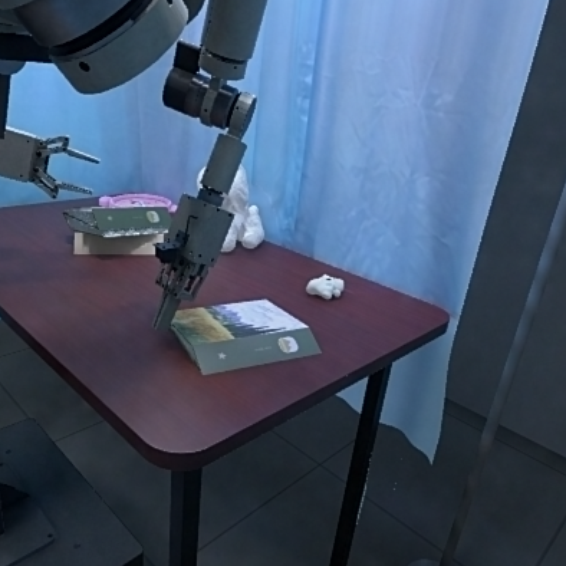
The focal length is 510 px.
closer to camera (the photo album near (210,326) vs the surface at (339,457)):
The photo album near (210,326)
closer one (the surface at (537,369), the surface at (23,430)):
The surface at (23,430)
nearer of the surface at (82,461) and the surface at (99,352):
The surface at (99,352)
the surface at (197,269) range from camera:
693 millimetres
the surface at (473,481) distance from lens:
1097 millimetres
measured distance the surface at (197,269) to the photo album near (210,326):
106 millimetres
